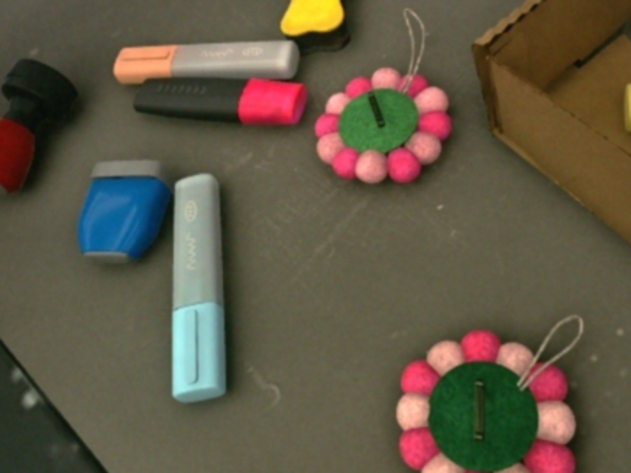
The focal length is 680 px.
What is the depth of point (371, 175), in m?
0.338
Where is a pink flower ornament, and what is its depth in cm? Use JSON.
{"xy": [417, 106], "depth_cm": 35.3}
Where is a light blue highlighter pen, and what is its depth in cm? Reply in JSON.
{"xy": [203, 249], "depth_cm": 33.7}
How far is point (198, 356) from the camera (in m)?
0.306
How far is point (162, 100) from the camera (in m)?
0.402
